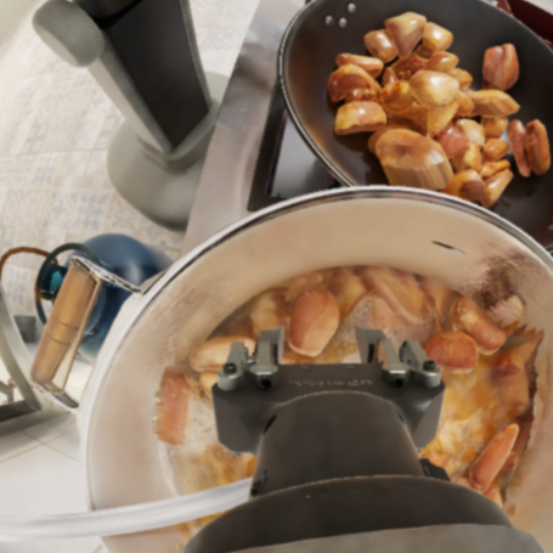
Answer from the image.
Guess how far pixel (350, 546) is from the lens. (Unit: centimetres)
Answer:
about 2.6 cm
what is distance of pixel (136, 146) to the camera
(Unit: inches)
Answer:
about 36.7 in
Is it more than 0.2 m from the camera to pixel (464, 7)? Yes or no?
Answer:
yes
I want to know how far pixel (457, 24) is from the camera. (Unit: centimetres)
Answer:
about 26.9 cm
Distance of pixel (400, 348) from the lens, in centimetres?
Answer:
about 15.7 cm
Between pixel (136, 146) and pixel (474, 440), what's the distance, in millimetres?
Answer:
about 1102 mm
